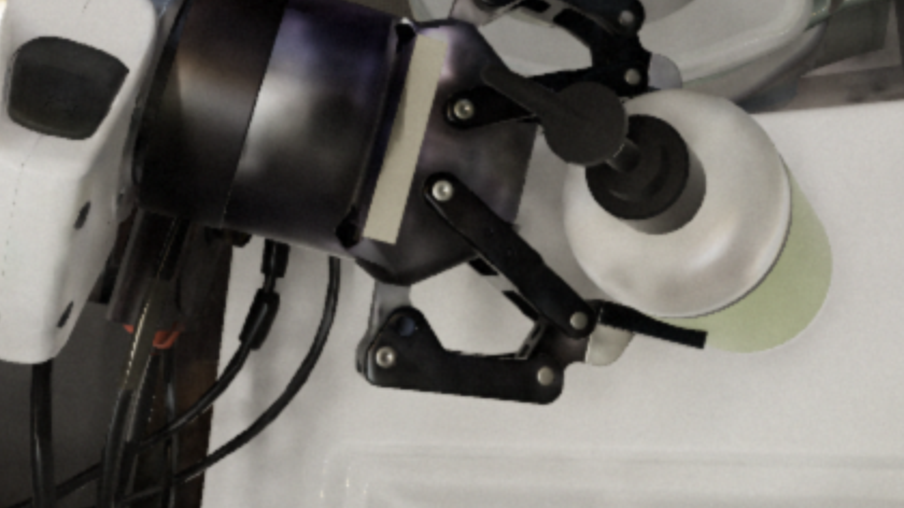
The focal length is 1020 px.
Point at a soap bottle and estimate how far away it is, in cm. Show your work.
Location: (747, 237)
Opposite edges: (635, 309), (774, 148)
Size in the image = sqrt((774 - 635)^2 + (309 - 148)^2) = 213 px
True size ≈ 6.0 cm
Depth = focal length * true size / size in the image = 1020 * 6.0 / 213 = 28.7 cm
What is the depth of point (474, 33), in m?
0.316
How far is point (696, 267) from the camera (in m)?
0.278
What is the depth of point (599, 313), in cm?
31.2
